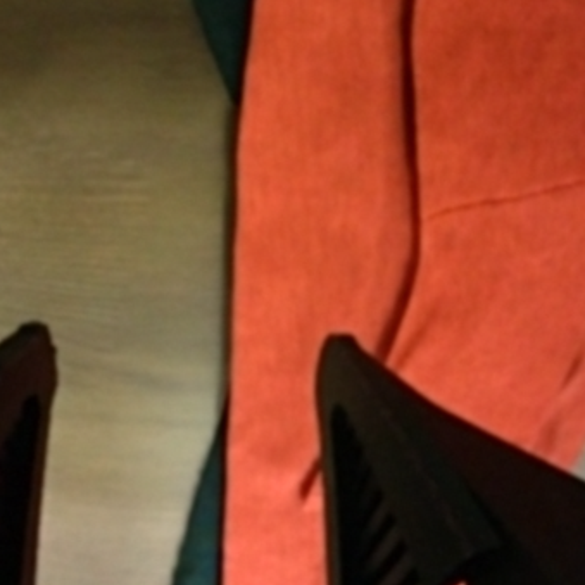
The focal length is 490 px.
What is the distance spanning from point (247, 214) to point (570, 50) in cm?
12.8

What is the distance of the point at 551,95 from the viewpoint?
146 millimetres

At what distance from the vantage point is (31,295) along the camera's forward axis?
15.5cm

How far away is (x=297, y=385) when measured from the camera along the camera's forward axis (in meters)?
0.168

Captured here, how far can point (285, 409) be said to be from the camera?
0.171 m

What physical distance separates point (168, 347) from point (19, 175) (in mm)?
79

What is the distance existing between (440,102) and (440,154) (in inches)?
0.62

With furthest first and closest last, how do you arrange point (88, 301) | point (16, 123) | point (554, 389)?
point (554, 389)
point (88, 301)
point (16, 123)

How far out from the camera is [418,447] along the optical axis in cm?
5.5

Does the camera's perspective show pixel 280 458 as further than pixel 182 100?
Yes

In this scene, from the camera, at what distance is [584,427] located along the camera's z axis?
0.717ft

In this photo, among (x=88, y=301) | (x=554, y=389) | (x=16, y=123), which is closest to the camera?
(x=16, y=123)

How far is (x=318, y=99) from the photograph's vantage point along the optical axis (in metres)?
0.135

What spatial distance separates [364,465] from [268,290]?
85mm

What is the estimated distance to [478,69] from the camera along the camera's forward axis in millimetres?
136

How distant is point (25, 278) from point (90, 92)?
6.8 centimetres

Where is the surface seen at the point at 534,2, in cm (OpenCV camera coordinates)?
(8.6, -9.0, 13.3)

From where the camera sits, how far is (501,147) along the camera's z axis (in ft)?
0.484

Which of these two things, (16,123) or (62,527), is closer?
(16,123)

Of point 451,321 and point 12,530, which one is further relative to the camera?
point 451,321

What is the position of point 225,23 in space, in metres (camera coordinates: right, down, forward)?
(-0.018, -0.080, 0.131)

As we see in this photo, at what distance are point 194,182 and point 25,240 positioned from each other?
0.202 feet

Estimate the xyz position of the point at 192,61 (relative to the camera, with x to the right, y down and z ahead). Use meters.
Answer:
(-0.030, -0.071, 0.137)
